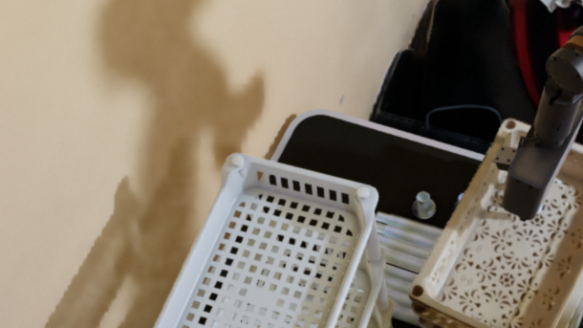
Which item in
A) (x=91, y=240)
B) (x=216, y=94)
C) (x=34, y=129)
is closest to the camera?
(x=34, y=129)

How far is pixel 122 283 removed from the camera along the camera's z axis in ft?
3.897

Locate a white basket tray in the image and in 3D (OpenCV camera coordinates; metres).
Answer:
(235,184), at (-0.061, 0.022, 1.044)

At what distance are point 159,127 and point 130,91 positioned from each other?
9.4cm

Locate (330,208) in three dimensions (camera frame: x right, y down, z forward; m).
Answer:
(0.042, 0.048, 1.029)

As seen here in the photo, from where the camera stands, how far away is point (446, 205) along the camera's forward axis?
1.378 meters

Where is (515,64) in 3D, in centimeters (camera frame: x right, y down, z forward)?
(46.7, -20.7, 197.9)

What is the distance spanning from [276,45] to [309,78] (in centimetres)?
17.0

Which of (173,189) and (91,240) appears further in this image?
(173,189)

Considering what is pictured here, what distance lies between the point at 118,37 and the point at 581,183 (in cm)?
65.4

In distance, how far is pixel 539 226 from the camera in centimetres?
125.9

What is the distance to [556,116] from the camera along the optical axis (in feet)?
3.454

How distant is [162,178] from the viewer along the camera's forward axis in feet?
3.940

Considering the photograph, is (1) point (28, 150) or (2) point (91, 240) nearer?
(1) point (28, 150)

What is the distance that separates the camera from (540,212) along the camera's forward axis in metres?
1.270

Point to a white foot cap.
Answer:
[420, 209]

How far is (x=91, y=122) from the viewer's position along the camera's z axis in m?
1.018

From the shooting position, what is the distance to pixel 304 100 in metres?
1.567

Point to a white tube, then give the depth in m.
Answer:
(434, 231), 1.338 m

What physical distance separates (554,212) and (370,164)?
11.57 inches
